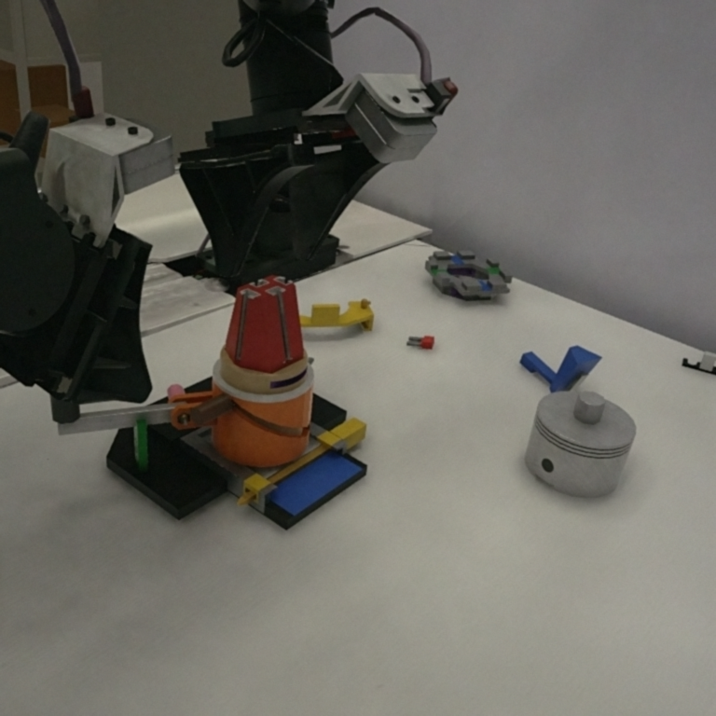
Prompt: Give the depth of the spot at pixel (631, 609) relative to the camera. Answer in m. Reply in plain English.
Response: It's roughly 0.579 m from the lens.

Prompt: How far from the camera would you say the beige hollow cylinder at (273, 381) is (m)? Reply in plain English.
Response: Close to 0.611 m.

Prompt: Along the viewing direction, how far away is the spot at pixel (667, 419) (m)? Reply in plain English.
Response: Estimated at 0.813 m.

Prompt: Which of the two, the spot at pixel (245, 353) or the spot at pixel (685, 684), is further from the camera? Reply in plain English.
Response: The spot at pixel (245, 353).

Prompt: Depth estimate for the spot at pixel (276, 228), please. Answer in m. Reply in plain English.
Response: Somewhere near 0.986 m.

Prompt: Can you tell if the piston at (578, 433) is more than 0.4 m away from the camera? Write 1 for yes and 0 for no.
Response: 1

Prompt: Is the blue wedge block at (580, 364) less than 0.5 m away from where the picture was taken? Write 1 for yes and 0 for no.
Response: 0

